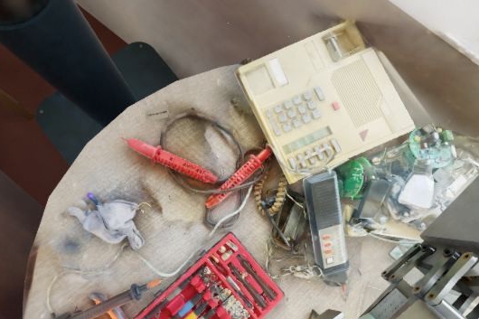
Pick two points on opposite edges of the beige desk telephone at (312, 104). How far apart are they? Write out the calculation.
Physical size ≈ 22.0 cm
Endpoints: (260, 127), (385, 73)
Size in the image = √((385 − 260)² + (127 − 73)²) = 136 px
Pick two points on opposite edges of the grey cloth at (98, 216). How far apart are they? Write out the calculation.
Physical size ≈ 12.1 cm
Endpoints: (67, 208), (135, 226)
Size in the image = √((135 − 67)² + (226 − 208)²) = 70 px
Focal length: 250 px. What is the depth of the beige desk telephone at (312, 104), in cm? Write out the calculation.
Distance = focal length × physical size ÷ size in the image = 250 × 22.0 ÷ 136 = 40.4 cm
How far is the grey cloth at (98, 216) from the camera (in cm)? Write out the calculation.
Distance = focal length × physical size ÷ size in the image = 250 × 12.1 ÷ 70 = 43.2 cm
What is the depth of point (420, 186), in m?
0.359
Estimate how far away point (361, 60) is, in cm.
41.0
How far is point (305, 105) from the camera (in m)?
0.407
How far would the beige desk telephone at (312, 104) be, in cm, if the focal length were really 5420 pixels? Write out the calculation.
Distance = focal length × physical size ÷ size in the image = 5420 × 22.0 ÷ 136 = 876.8 cm
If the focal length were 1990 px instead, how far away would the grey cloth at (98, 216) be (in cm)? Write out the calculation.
Distance = focal length × physical size ÷ size in the image = 1990 × 12.1 ÷ 70 = 344.0 cm
